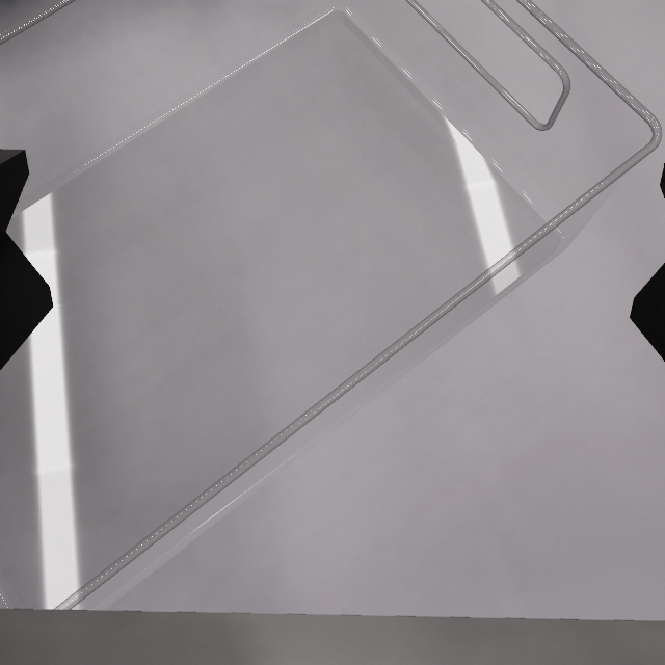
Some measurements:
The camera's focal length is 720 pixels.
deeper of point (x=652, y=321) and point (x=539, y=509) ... point (x=539, y=509)
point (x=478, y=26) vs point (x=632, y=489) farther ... point (x=478, y=26)
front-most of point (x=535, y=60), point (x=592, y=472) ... point (x=592, y=472)
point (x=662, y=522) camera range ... 260 mm
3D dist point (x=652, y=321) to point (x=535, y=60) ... 263 mm
